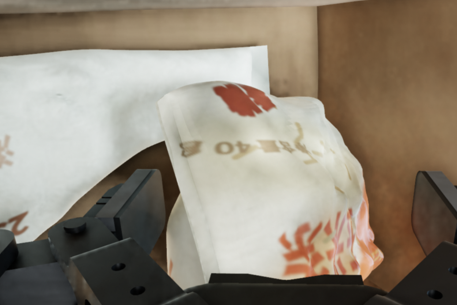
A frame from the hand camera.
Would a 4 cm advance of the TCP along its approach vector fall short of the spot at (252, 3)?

no

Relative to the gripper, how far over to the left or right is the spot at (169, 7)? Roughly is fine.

4 cm left, approximately.

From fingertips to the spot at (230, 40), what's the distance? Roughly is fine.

Looks like 7 cm.

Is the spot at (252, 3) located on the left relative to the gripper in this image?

yes

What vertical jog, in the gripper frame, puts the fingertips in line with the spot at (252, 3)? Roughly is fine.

It's 6 cm up.

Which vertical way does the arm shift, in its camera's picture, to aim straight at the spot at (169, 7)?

Up, in its own frame.

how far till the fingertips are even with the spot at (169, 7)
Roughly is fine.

2 cm in the pointing direction.

